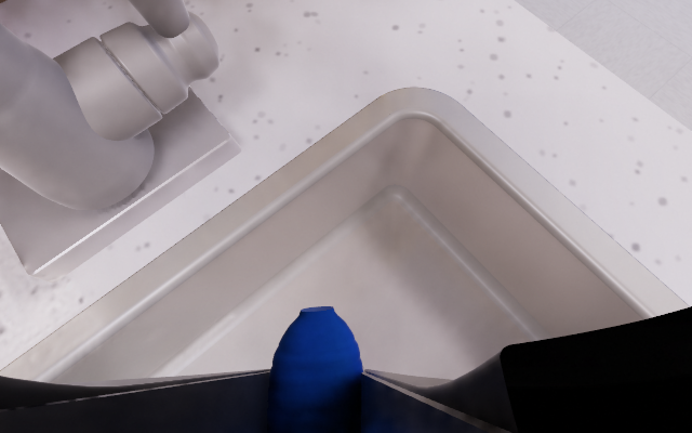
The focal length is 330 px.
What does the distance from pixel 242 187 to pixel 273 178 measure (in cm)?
1.4

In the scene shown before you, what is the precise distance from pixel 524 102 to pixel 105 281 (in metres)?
0.20

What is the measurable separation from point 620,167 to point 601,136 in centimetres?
1.6

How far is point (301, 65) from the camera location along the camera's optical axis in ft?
0.53

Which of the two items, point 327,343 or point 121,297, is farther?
point 121,297

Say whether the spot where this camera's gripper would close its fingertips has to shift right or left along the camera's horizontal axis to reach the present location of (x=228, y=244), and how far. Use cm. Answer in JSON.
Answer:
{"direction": "left", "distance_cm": 3.9}

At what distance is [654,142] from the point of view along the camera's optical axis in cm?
14.8

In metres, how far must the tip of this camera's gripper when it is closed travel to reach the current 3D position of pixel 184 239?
0.08

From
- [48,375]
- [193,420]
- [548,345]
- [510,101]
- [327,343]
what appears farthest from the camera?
[510,101]

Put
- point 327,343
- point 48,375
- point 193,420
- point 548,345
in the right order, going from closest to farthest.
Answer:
point 548,345 < point 193,420 < point 327,343 < point 48,375

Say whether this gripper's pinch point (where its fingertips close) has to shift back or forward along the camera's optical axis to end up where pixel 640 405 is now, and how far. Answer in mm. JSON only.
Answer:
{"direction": "back", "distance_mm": 64}

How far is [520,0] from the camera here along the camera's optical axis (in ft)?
3.21

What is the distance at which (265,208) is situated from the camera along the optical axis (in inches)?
5.41

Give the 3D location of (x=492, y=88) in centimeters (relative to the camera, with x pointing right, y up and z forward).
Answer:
(7.0, 6.1, 15.8)

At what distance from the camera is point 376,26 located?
0.17 meters

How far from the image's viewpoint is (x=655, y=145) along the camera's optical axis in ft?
0.48

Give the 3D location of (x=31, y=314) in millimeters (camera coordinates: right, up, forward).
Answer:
(-121, -38, 127)

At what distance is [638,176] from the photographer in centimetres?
14.3

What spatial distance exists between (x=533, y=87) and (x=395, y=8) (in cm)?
8.1

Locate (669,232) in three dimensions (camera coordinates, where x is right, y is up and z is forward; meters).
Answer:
(0.133, -0.006, 0.136)

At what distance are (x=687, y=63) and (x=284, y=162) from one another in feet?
4.22

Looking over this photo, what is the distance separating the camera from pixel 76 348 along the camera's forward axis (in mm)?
121

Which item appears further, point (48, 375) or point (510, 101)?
point (510, 101)

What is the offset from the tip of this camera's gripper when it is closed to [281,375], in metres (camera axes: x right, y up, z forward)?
(-0.006, 0.009, -0.013)

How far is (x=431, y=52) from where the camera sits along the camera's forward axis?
0.541 ft

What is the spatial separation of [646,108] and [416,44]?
4.37 inches

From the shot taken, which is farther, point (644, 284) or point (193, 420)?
point (644, 284)
